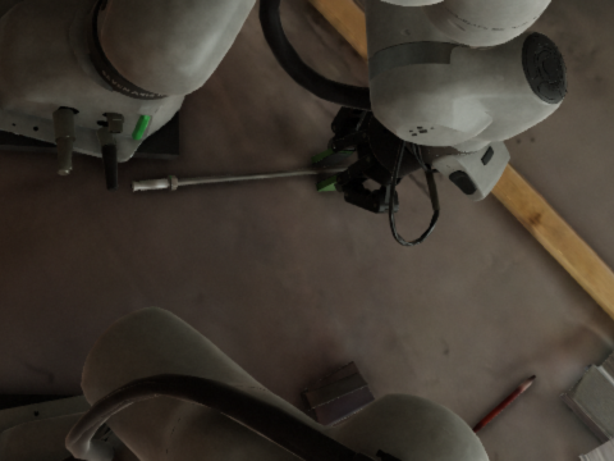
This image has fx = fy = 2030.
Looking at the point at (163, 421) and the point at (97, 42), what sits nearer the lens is the point at (163, 421).
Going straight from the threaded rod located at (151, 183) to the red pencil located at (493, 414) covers 0.43 metres.
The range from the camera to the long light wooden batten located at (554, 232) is 2.20 metres.
